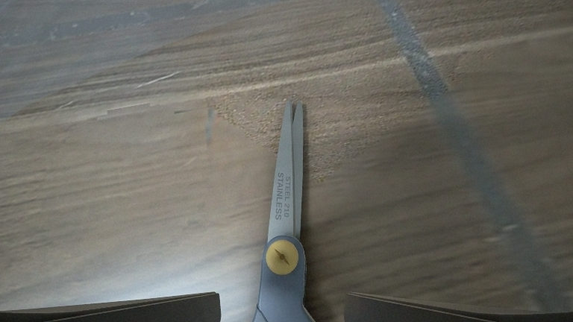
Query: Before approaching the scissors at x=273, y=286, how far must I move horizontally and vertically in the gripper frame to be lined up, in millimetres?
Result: 5 mm to the left, then 12 mm down
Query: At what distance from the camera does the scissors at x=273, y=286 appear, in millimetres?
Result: 106 mm
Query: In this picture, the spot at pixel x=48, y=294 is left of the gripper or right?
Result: left
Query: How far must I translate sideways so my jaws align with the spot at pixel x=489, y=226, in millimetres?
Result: 120 mm to the right
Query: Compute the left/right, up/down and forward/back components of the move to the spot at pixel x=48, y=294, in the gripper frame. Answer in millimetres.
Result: 123 mm to the left, then 23 mm down, then 28 mm forward
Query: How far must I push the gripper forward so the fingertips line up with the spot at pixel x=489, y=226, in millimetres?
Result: 48 mm
